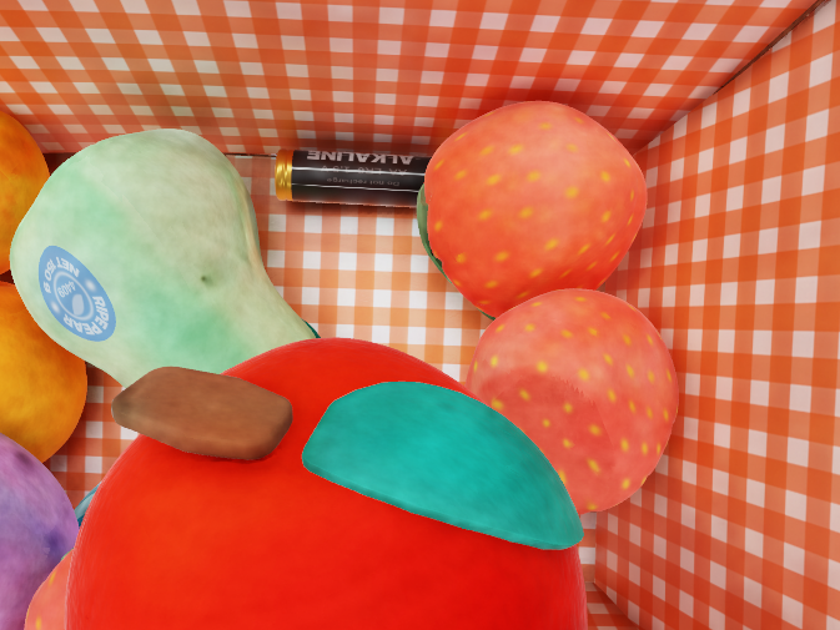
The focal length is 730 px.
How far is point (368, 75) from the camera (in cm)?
17.2
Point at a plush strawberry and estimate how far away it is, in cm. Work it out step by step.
Location: (521, 207)
Opposite edges: (452, 284), (606, 129)
Size in pixels = sqrt((606 - 452)^2 + (284 - 129)^2) = 218 px
Physical size: about 4.9 cm
Depth = focal length * physical size / size in pixels = 730 * 4.9 / 218 = 16.4 cm
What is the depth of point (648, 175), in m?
0.194
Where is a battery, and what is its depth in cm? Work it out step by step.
Location: (326, 176)
Opposite edges: (351, 204), (354, 152)
Size in pixels = sqrt((354 - 351)^2 + (204 - 152)^2) = 52 px
Physical size: about 1.4 cm
Depth = focal length * physical size / size in pixels = 730 * 1.4 / 52 = 19.7 cm
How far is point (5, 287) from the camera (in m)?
0.200
